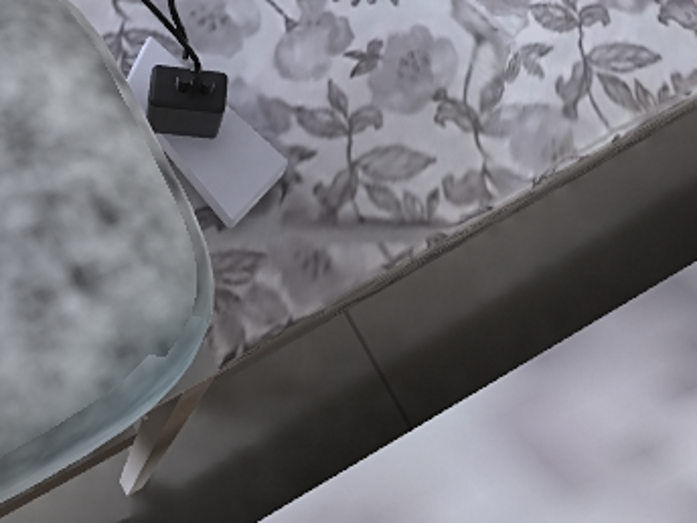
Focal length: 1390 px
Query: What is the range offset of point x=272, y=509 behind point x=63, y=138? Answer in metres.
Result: 1.153 metres
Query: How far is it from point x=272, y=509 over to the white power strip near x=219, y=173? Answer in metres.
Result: 0.807 metres
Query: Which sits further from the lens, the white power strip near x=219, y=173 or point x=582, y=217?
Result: Point x=582, y=217
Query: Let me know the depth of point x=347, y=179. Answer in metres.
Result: 1.050 metres
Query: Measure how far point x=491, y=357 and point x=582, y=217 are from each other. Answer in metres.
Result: 0.236 metres
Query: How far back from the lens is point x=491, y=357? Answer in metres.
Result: 1.813 metres
